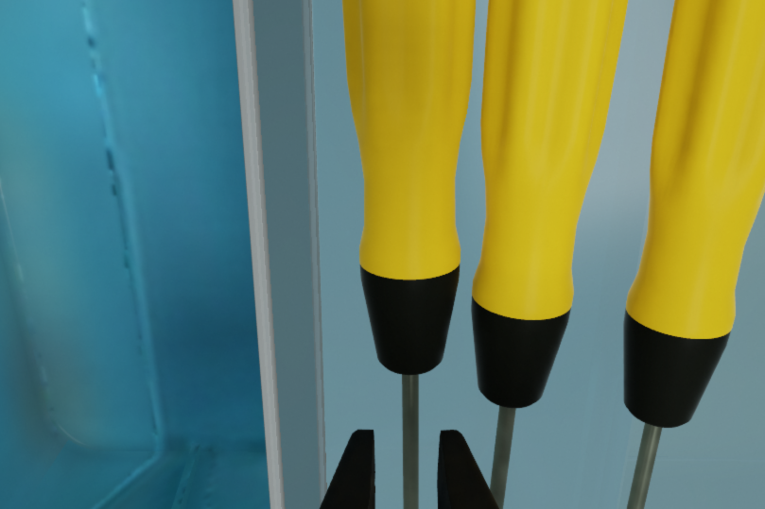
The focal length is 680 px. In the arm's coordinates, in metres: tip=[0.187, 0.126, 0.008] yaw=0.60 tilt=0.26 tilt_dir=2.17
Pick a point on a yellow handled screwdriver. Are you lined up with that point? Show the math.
Yellow handled screwdriver: pixel (760, 12)
Where the gripper would land: (405, 427)
Error right in the picture ≈ 0.043 m
Error up in the picture ≈ 0.070 m
Picture right, in the arm's axes = (cos(yaw), sin(yaw)) = (cos(0.60), sin(0.60)) = (0.825, 0.565)
Picture up, in the arm's axes = (-sin(yaw), cos(yaw)) = (-0.565, 0.825)
Move = error right × picture right + error up × picture up = 0.043 × (0.825, 0.565) + 0.070 × (-0.565, 0.825) = (-0.004, 0.082) m
Target = tip + move = (0.187, 0.126) + (-0.004, 0.082) = (0.183, 0.208) m
Distance to move = √((-0.004)² + 0.082²) = 0.082 m
Lined up (within 0.02 m)? 0.082 ≥ 0.02, so no
